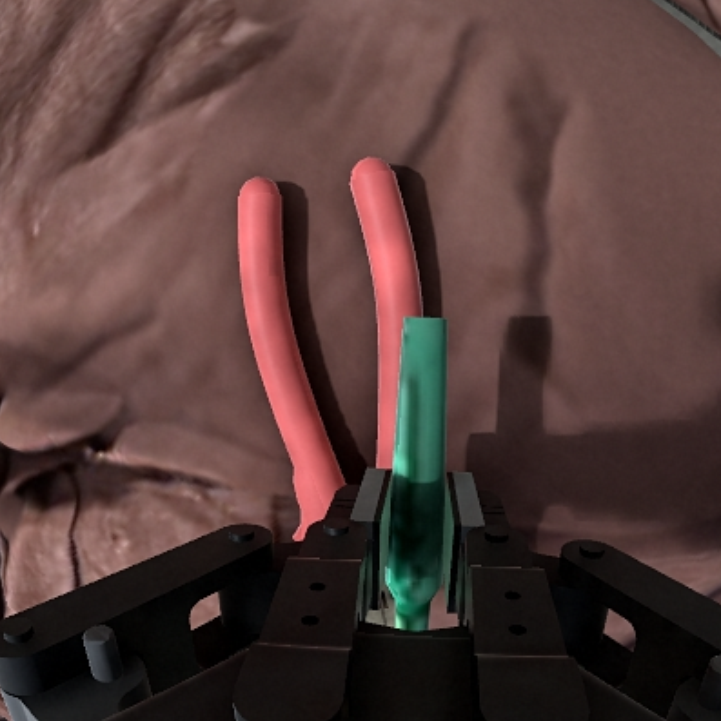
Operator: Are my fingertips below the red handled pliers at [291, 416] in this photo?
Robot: Yep.
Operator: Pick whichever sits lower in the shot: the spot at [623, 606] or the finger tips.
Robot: The spot at [623, 606].
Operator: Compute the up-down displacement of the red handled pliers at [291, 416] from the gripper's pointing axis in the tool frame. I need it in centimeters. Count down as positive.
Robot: -1.7
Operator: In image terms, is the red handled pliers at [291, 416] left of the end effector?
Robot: Yep.
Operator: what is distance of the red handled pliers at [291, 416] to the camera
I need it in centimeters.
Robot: 18.3
